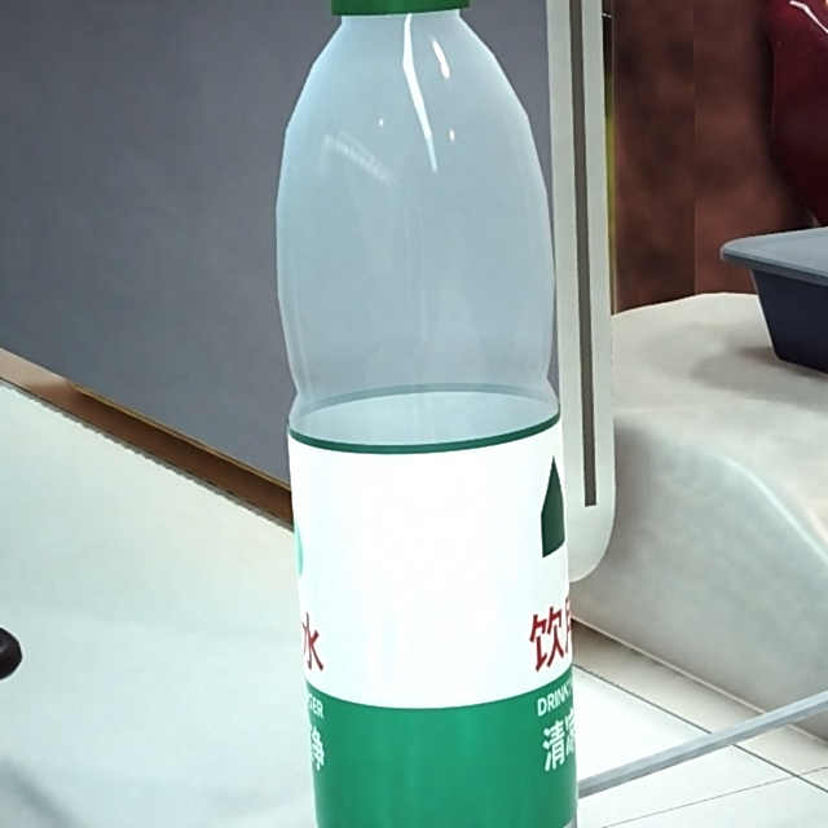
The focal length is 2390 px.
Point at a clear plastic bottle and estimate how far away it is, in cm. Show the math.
Position in the image: (383, 591)
Opposite edges: (287, 429), (561, 416)
Apparent span = √((561 - 287)² + (429 - 416)²) = 274 px
Actual span ≈ 5.7 cm
Depth = focal length · actual span / apparent span = 2390 · 5.7 / 274 = 49.7 cm
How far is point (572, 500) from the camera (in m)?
0.688
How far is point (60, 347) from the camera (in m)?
1.074
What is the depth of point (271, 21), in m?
0.821
